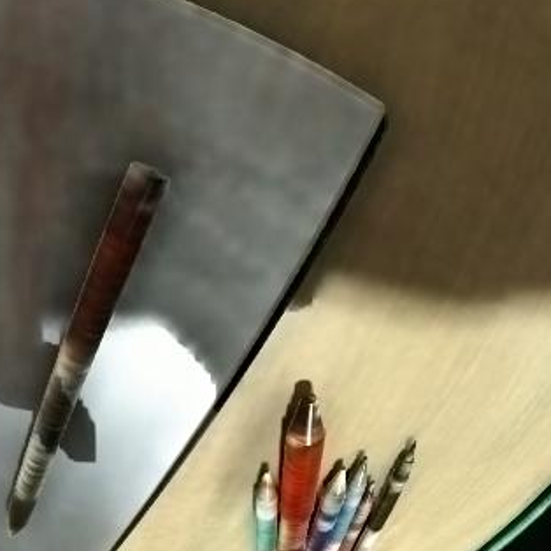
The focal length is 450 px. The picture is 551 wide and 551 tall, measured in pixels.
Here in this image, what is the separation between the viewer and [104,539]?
130mm

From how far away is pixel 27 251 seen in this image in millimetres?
79

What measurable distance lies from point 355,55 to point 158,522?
179 mm

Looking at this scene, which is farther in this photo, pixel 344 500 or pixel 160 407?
pixel 344 500

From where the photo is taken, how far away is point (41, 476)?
0.100 metres

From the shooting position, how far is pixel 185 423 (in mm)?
109

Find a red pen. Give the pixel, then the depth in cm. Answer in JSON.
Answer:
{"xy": [309, 437], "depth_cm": 13.5}

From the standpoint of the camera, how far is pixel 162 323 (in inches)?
3.68

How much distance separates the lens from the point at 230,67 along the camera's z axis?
73 mm

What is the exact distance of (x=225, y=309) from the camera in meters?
0.095

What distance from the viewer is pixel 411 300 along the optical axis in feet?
0.437

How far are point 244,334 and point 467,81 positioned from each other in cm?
8.8

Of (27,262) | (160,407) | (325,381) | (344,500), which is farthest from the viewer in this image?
(344,500)

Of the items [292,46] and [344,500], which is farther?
[344,500]

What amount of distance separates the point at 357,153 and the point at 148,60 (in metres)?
0.043

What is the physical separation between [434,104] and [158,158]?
7.4cm

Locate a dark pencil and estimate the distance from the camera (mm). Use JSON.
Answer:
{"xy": [123, 246], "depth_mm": 76}

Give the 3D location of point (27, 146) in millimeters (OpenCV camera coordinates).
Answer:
(-44, -24, 70)

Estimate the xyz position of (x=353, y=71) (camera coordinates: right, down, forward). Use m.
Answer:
(0.020, -0.048, 0.099)
